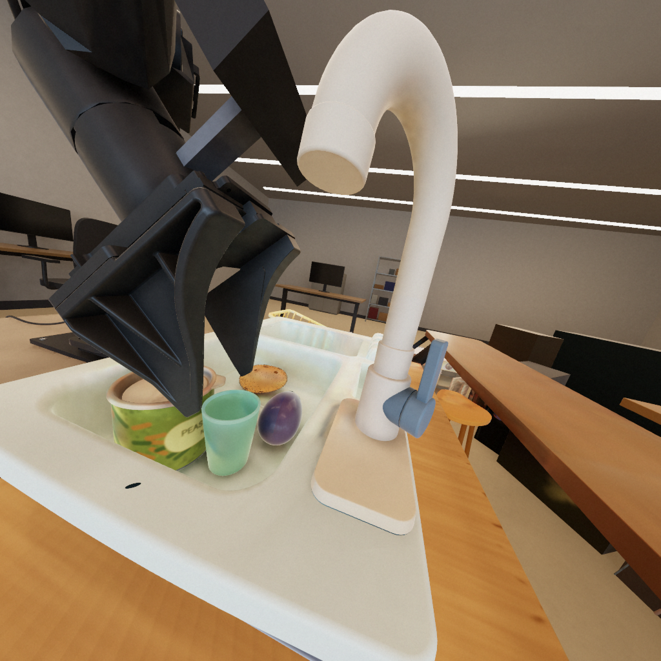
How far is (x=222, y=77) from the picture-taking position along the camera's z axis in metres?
0.07

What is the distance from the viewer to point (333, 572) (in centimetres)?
7.3

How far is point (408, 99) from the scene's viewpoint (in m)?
0.07

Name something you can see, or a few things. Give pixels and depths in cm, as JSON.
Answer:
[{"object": "stool", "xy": [453, 401], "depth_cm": 105.4}, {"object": "white faucet", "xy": [351, 91], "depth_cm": 5.1}, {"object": "orange-brown spotted oval food", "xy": [260, 377], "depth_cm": 25.1}, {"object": "purple eggplant", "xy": [279, 426], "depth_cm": 17.7}, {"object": "mint green cup", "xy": [235, 428], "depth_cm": 14.3}]

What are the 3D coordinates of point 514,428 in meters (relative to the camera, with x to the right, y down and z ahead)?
(0.161, 0.086, 0.180)

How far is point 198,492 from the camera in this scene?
3.55 inches

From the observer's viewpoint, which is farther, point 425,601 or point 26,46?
point 26,46

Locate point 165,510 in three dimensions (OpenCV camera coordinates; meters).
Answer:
(-0.066, 0.072, 0.082)

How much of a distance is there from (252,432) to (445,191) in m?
0.20

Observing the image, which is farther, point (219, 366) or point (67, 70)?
point (219, 366)

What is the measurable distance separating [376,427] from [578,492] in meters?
0.12

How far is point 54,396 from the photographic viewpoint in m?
0.13

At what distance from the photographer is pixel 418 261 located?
11.2 centimetres

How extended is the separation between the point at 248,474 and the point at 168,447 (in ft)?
0.20

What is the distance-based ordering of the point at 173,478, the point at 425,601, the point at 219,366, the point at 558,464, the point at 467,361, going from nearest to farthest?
the point at 425,601
the point at 173,478
the point at 558,464
the point at 219,366
the point at 467,361

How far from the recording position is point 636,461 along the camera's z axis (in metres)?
0.15

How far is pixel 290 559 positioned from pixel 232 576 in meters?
0.02

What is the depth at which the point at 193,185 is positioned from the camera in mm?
90
